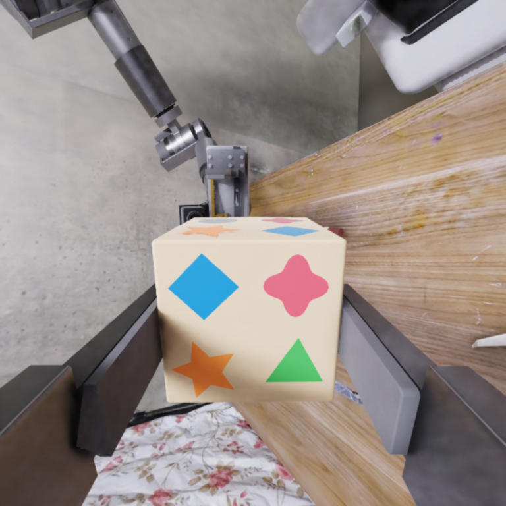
From the end effector fingertips to the toy airplane at column 499, row 340 it is thirty-three centimetres.
